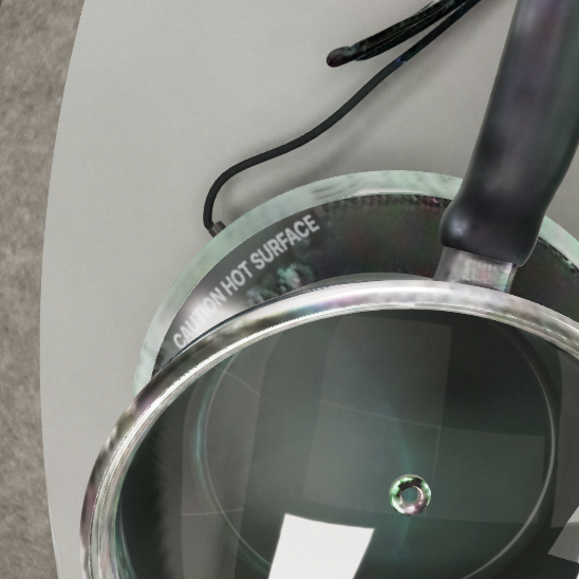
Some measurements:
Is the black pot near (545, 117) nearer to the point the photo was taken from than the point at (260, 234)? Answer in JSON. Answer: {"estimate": true}
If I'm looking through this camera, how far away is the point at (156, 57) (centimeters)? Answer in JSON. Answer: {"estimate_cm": 29.4}
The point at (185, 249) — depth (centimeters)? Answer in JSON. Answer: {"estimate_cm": 30.8}
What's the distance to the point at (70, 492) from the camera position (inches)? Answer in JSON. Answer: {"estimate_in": 13.7}
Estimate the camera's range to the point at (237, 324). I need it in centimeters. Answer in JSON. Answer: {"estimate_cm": 11.9}
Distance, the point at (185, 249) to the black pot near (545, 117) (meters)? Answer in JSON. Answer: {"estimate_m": 0.226}
